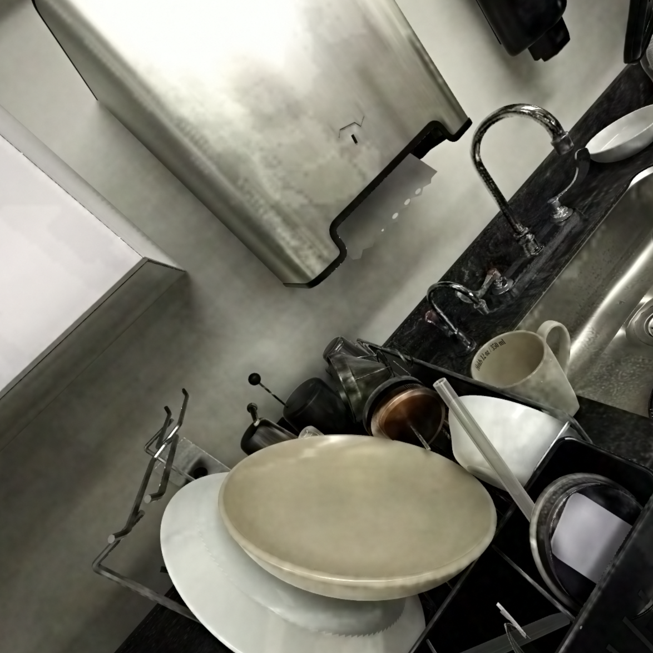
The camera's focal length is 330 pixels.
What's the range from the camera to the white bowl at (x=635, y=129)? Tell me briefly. It's roughly 705 millimeters from the lens.
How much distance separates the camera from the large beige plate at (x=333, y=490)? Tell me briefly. About 321 millimeters.
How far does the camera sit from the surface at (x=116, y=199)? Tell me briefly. 501 millimeters or so.
